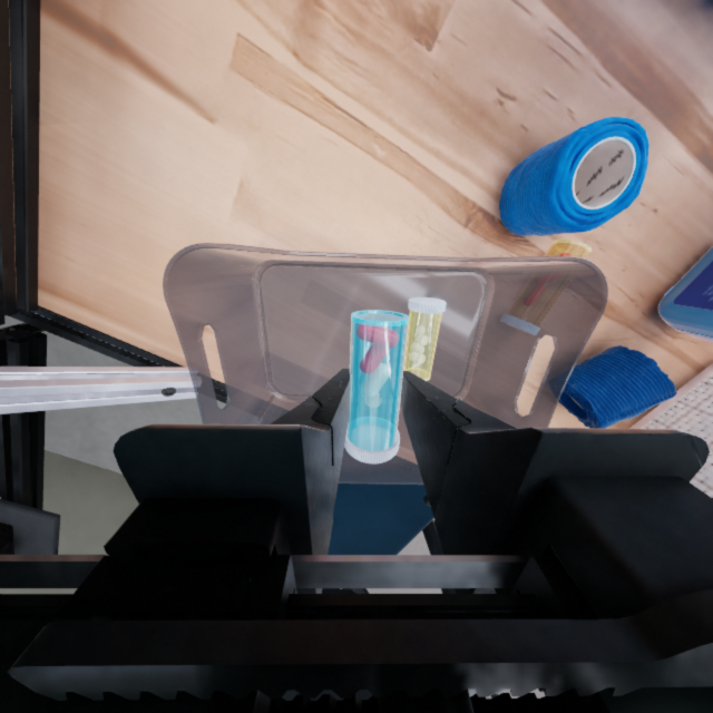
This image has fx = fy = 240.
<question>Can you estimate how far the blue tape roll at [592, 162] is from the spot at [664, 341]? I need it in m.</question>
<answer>around 0.182 m</answer>
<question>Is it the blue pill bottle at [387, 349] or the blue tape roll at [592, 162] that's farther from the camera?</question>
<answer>the blue tape roll</answer>
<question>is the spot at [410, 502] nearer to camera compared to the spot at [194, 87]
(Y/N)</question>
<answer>N</answer>
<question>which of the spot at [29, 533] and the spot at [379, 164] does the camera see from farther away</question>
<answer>the spot at [29, 533]</answer>
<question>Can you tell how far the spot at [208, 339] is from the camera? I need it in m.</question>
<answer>around 0.199 m</answer>
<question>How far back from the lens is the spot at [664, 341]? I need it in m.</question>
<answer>around 0.203 m</answer>
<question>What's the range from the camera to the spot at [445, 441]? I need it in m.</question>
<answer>around 0.066 m</answer>
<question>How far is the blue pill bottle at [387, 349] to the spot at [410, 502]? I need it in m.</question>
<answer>around 0.603 m</answer>
